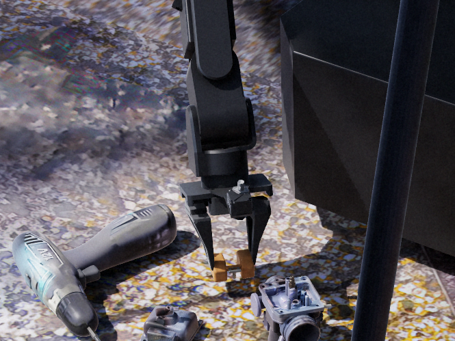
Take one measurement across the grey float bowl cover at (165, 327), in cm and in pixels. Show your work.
Real span ≈ 6.3 cm
Edges: (144, 322), (195, 334)
Apparent span = √((195 - 144)² + (334 - 322)²) = 52 px
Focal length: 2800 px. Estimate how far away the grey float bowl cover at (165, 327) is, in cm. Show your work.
Distance = focal length × real span / apparent span = 2800 × 6.3 / 52 = 339.2 cm
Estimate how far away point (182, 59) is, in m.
3.801
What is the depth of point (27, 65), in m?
3.803
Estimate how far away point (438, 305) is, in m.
3.312
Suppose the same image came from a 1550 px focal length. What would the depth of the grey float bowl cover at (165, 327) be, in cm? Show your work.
Distance = focal length × real span / apparent span = 1550 × 6.3 / 52 = 187.8 cm
